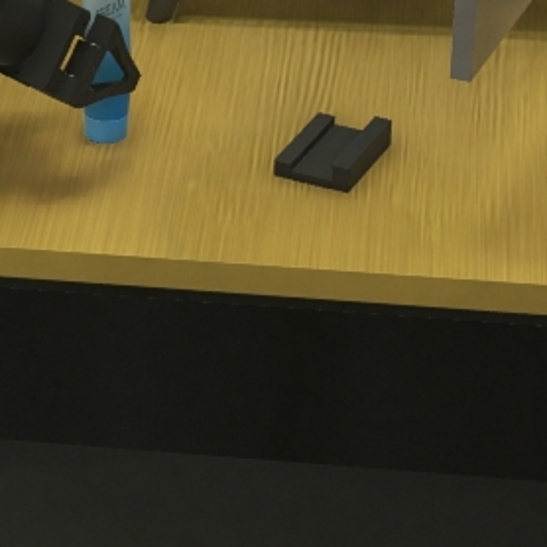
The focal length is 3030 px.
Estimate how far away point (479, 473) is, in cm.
308.8
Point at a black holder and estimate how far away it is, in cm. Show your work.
Position in the image: (323, 162)
Endpoints: (285, 149), (379, 155)
Size in pixels = √((379 - 285)² + (155 - 149)²) = 94 px
Physical size ≈ 6.9 cm
Depth = focal length · physical size / size in pixels = 3030 · 6.9 / 94 = 222.4 cm
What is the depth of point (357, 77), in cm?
233.9
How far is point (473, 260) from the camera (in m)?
2.09
